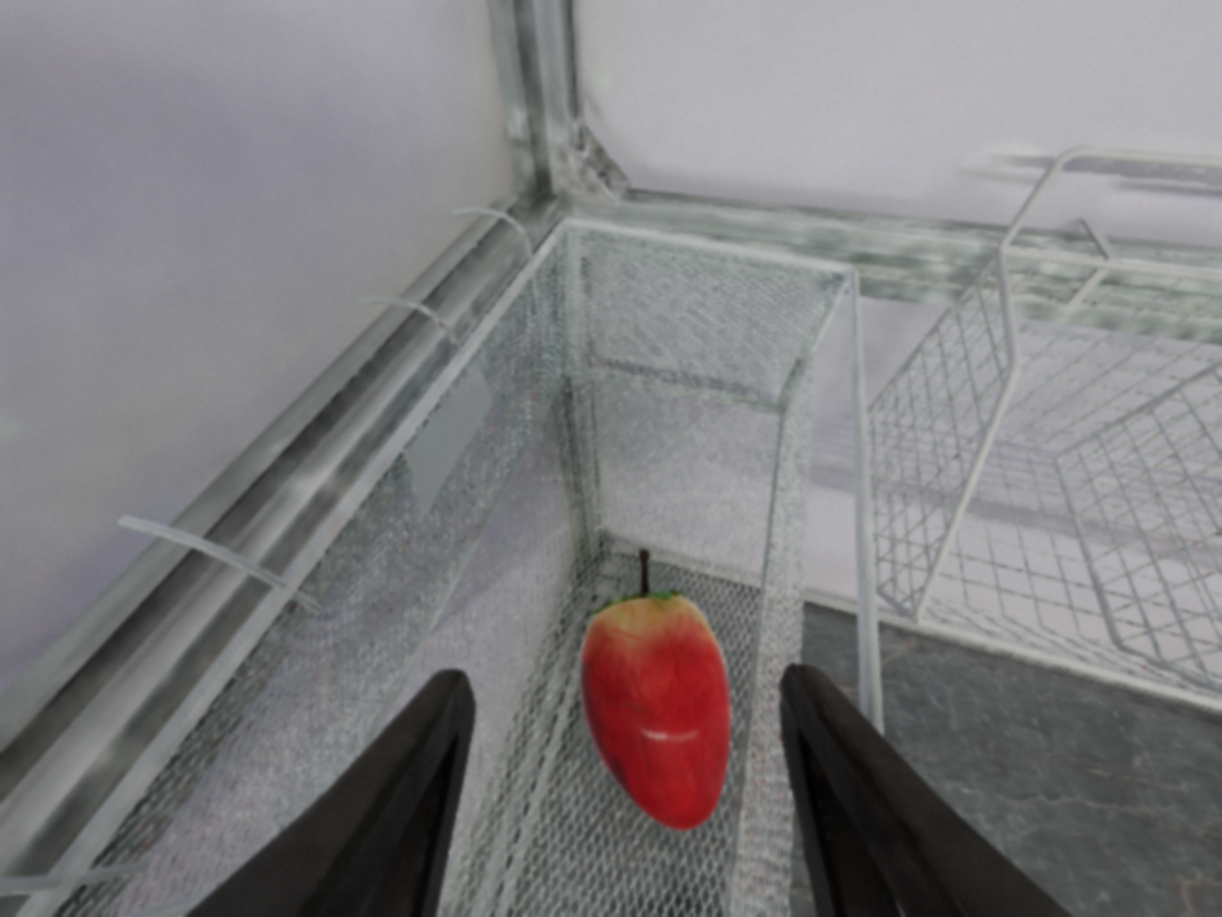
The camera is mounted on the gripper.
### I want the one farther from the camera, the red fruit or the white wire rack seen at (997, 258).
The white wire rack.

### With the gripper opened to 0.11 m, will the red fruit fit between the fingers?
Yes.

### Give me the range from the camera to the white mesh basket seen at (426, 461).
About 0.152 m.

